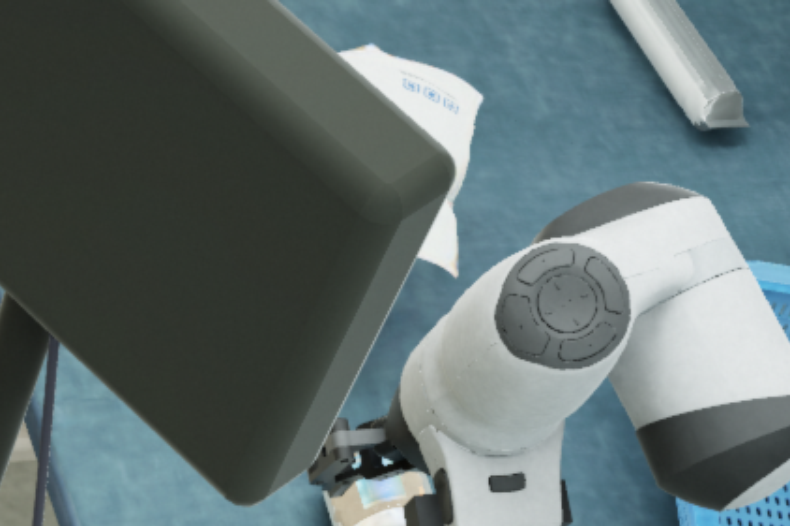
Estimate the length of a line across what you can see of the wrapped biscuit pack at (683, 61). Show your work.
True size ≈ 4.0 cm
Endpoints: (661, 76), (707, 45)
Apparent size = √((707 − 661)² + (76 − 45)²) = 55 px
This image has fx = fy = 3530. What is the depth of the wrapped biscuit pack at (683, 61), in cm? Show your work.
Distance = focal length × true size / apparent size = 3530 × 4.0 / 55 = 256.7 cm
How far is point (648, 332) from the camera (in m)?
1.902
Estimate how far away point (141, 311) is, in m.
1.096
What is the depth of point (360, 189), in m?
1.006
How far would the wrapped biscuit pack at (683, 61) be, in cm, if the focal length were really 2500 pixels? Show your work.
Distance = focal length × true size / apparent size = 2500 × 4.0 / 55 = 181.8 cm
